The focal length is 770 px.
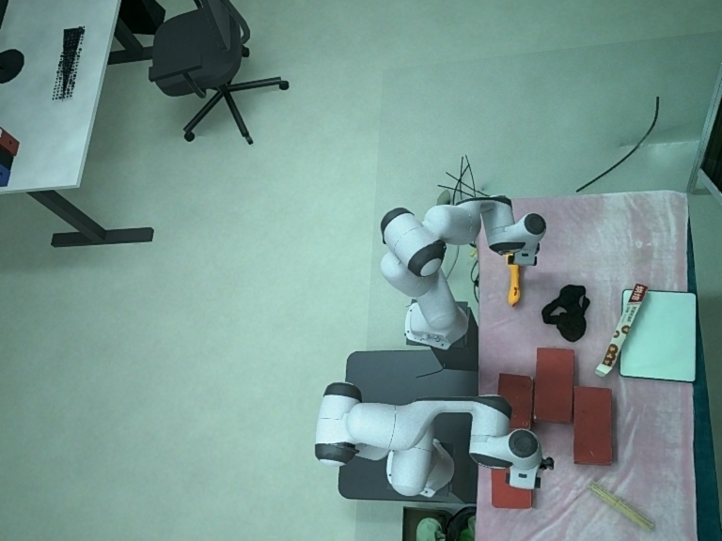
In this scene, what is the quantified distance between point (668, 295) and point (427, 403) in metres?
1.067

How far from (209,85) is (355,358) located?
5.032ft

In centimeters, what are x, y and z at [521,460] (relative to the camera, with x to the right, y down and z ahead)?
(39.4, 46.8, 189.7)

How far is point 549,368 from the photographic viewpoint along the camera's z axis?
99.09 inches

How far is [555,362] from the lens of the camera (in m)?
2.520

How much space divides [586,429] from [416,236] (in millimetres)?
873

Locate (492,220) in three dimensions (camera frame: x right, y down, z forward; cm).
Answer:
(40.2, -15.4, 236.9)

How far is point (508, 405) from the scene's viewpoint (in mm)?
1984

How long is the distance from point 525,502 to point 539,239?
81.2cm

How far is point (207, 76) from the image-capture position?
3.763 meters

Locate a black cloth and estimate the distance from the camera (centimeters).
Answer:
(565, 324), 260.1 centimeters

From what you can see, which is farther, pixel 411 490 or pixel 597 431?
pixel 597 431

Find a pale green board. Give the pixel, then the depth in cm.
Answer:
[670,348], 248.9 cm

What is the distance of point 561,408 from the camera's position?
245.9 centimetres

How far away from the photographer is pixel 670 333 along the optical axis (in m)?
2.507

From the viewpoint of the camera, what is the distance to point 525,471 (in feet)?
6.572

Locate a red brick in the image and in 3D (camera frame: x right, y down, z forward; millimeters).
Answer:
[596, 412], at (740, 447, 2426)

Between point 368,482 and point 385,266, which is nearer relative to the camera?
point 385,266

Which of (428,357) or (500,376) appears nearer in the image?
(500,376)

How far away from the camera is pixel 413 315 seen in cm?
269.2
